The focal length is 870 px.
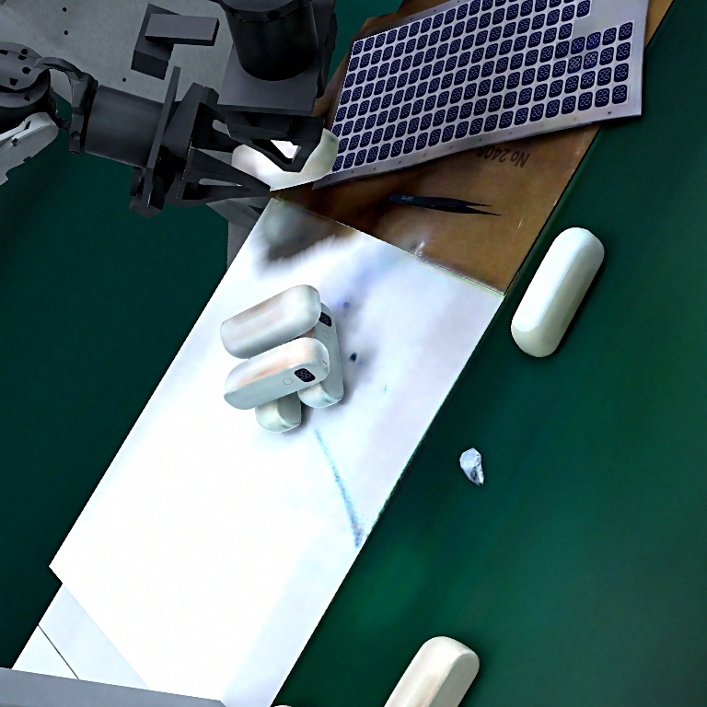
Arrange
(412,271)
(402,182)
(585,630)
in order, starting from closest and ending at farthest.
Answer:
(585,630), (412,271), (402,182)

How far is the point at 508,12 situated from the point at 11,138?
498mm

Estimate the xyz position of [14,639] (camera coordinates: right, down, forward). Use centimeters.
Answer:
(-84.5, 71.2, 217.4)

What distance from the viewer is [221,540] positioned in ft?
2.709

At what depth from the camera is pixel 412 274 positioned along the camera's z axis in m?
0.819

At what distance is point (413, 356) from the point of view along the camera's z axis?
780 millimetres

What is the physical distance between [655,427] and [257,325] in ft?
1.200

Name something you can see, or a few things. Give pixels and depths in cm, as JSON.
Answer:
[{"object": "dark blue label sheet", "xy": [418, 94], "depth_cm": 90.7}, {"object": "small white scrap", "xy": [475, 477], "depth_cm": 69.1}, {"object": "white rounded bar", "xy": [456, 668], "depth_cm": 61.0}, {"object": "black tweezers", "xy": [444, 205], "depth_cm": 81.2}]

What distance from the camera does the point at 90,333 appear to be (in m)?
2.519

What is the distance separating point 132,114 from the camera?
709 mm

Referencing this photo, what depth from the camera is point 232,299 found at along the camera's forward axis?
95.9 cm

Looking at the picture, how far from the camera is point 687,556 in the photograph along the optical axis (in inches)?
22.84

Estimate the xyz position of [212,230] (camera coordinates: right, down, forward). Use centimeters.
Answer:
(-38.4, -33.4, 237.6)

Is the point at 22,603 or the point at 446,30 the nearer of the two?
the point at 446,30

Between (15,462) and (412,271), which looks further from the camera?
(15,462)

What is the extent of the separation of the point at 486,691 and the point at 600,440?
19.9 centimetres

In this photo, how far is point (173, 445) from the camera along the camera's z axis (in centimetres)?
92.0

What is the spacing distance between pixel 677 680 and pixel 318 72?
1.517 feet
